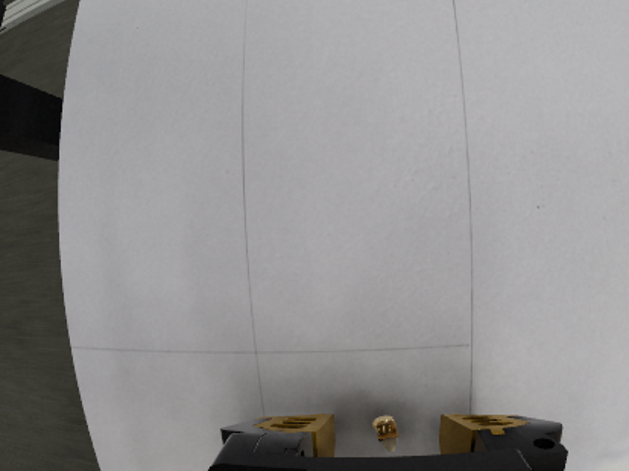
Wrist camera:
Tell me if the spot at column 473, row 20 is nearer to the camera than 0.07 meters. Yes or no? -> no
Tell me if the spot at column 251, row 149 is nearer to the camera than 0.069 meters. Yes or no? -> no
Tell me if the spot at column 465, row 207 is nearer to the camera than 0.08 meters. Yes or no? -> no
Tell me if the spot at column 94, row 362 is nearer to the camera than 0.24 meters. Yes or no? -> yes
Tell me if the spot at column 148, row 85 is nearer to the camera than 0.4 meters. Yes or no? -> yes
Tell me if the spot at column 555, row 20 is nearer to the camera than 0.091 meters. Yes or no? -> no
